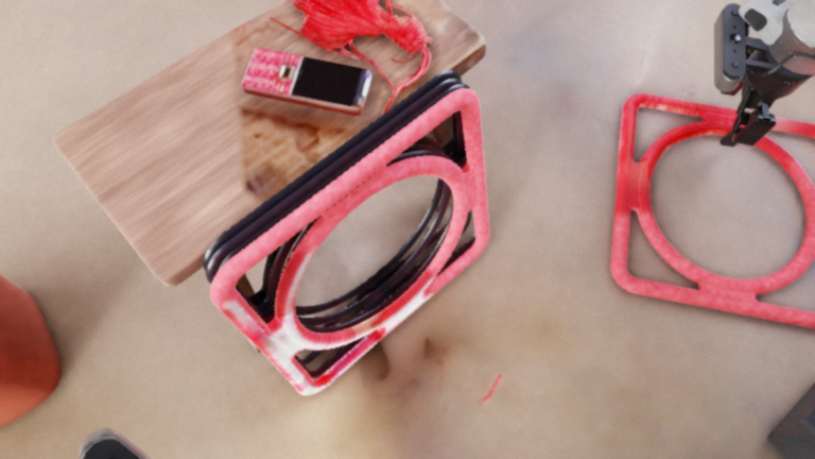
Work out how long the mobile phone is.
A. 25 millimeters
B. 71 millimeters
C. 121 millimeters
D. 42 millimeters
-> C
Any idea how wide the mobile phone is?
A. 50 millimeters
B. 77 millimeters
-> A
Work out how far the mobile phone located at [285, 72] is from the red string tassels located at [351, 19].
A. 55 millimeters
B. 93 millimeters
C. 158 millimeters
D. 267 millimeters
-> B
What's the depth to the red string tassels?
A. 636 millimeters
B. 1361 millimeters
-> A
